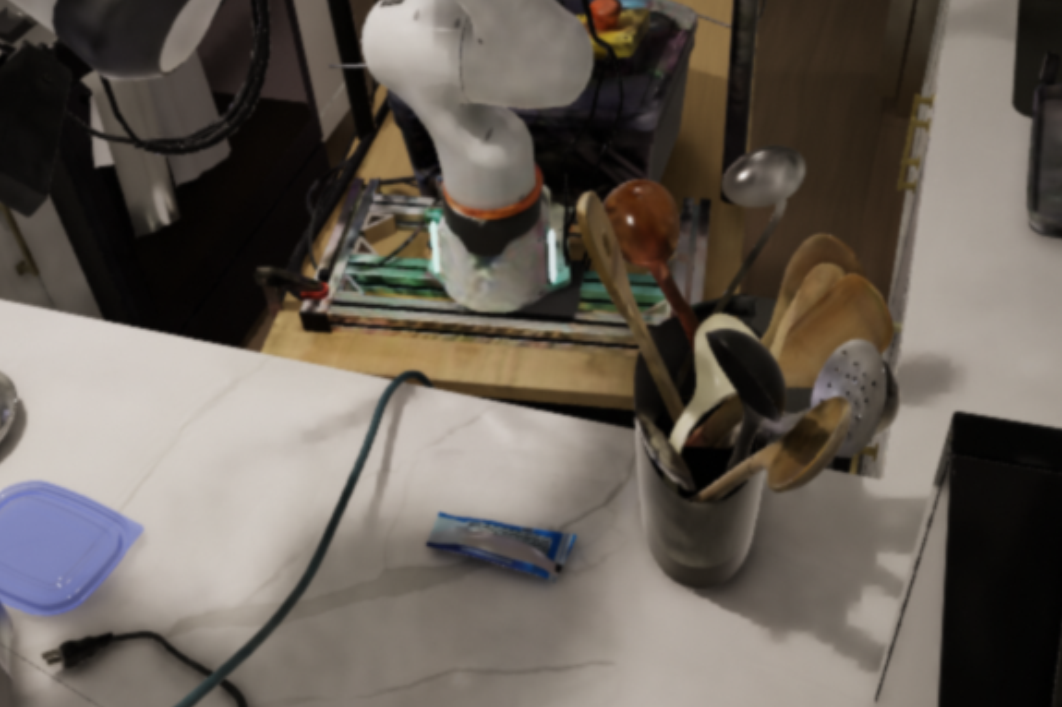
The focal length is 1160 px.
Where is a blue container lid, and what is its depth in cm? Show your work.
Pixel: (58, 528)
Opposite edges: (14, 608), (73, 491)
Size in pixels = sqrt((73 - 14)**2 + (608 - 491)**2) = 131 px
Actual size ~ 12.2 cm
Depth = focal length * actual size / size in pixels = 1160 * 12.2 / 131 = 108.0 cm
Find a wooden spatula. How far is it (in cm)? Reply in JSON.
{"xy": [597, 231], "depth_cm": 86.8}
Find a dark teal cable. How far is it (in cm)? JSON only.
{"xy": [261, 634], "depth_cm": 84.5}
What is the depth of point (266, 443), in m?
1.133
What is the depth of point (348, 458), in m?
1.115
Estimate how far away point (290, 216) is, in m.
2.633
